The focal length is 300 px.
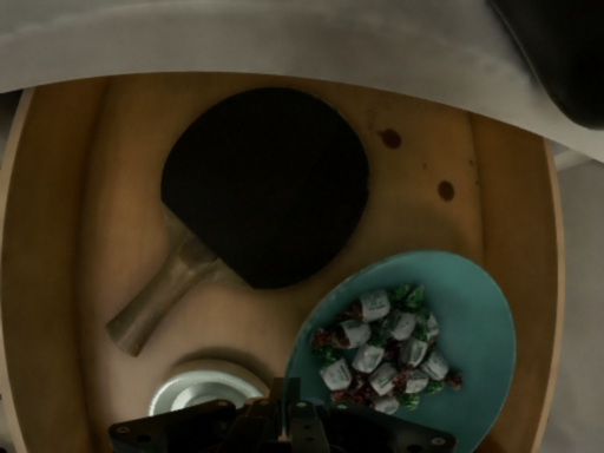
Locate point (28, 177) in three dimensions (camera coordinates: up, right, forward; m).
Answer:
(0.031, -0.171, 0.135)

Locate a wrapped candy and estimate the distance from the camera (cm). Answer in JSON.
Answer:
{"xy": [376, 299], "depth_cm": 20.7}

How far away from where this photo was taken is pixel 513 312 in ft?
0.705

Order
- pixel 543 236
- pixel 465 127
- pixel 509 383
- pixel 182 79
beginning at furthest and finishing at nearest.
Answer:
pixel 465 127, pixel 182 79, pixel 543 236, pixel 509 383

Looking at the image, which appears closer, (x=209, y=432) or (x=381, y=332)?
(x=209, y=432)

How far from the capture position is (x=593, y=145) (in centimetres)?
13.0

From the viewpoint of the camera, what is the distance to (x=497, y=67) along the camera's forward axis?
9.0cm

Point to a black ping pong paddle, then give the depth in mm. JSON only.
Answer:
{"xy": [304, 197], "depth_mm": 228}

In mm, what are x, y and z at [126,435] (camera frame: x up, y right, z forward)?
(-73, -61, 76)

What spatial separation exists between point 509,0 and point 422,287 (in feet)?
0.633

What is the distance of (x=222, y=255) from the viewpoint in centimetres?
20.9

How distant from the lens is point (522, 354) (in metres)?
0.196

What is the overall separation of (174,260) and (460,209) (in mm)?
253

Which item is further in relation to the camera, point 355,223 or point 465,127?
point 465,127

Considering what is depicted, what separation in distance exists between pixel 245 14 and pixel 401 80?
67mm

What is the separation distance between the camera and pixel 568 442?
0.551ft

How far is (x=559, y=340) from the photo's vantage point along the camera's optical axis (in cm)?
16.6

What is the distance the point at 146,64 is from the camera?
0.314 ft

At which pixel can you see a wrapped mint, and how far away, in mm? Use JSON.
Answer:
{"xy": [406, 358], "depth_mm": 199}

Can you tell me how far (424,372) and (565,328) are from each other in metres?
0.170
